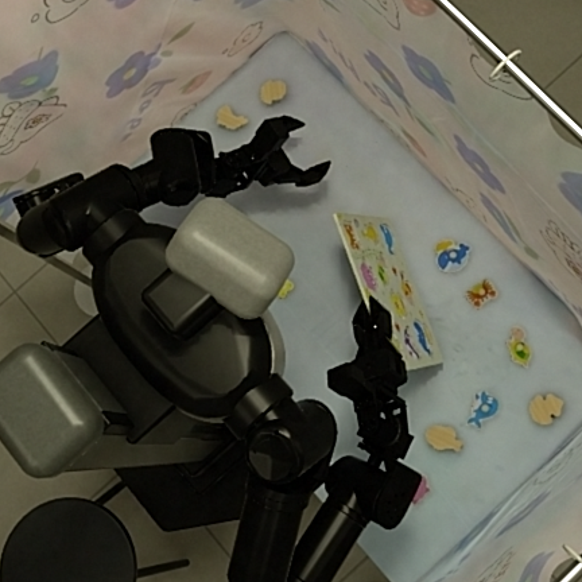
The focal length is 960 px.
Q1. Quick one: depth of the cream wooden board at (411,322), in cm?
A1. 182 cm.

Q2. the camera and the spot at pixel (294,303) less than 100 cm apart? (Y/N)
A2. N.

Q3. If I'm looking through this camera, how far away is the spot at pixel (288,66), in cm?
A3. 203 cm.

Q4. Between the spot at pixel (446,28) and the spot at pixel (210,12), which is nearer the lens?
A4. The spot at pixel (446,28).

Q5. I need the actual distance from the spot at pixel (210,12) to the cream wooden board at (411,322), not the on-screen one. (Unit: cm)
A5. 68 cm.

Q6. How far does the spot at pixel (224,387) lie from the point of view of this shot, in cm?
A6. 131 cm.

